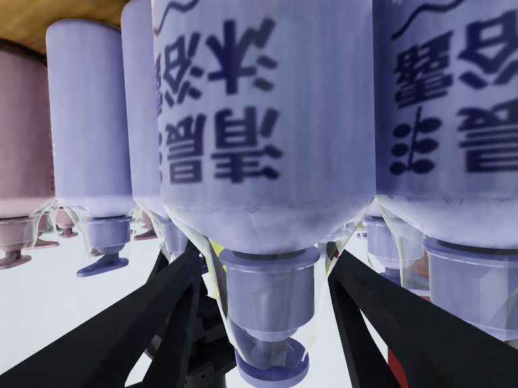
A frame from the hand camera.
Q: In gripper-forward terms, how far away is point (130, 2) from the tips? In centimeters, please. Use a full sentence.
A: The approach depth from the fingertips to point (130, 2) is about 15.1 centimeters.
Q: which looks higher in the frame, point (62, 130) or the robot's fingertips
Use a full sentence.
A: In the frame, point (62, 130) appears higher than the robot's fingertips.
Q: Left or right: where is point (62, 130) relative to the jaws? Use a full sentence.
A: Compared with the jaws, point (62, 130) is off to the left.
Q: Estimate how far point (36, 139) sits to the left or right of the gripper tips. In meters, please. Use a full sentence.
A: To be in line with point (36, 139), the fingertips should slide 0.230 meters to the left.
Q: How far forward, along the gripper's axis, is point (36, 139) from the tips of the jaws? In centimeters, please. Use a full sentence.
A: In the gripper's forward direction, the gap from the tips to point (36, 139) measures 18.2 centimeters.
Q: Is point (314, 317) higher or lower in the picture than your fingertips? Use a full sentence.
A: In the picture, point (314, 317) appears lower than the fingertips.
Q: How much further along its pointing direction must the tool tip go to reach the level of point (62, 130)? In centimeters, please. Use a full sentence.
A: The approach-axis offset between the TCP and point (62, 130) is 13.0 centimeters.
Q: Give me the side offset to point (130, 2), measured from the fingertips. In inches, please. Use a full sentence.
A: In the left-right direction, point (130, 2) is displaced from the claw by 3.7 inches to the left.
